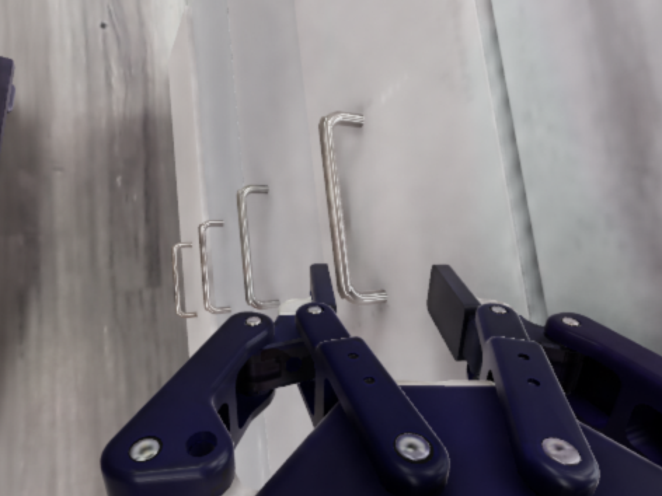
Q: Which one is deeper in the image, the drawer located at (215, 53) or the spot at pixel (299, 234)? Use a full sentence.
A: Of the spot at pixel (299, 234) and the drawer located at (215, 53), the more remote from the camera is the drawer located at (215, 53).
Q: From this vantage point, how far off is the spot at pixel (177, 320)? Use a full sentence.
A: The spot at pixel (177, 320) appears at a camera distance of 0.717m.
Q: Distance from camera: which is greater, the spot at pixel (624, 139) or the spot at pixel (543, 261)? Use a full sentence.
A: Between the spot at pixel (624, 139) and the spot at pixel (543, 261), the more distant from the lens is the spot at pixel (543, 261).
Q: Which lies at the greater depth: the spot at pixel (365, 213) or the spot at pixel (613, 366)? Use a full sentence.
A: Between the spot at pixel (365, 213) and the spot at pixel (613, 366), the object deeper in the scene is the spot at pixel (365, 213).
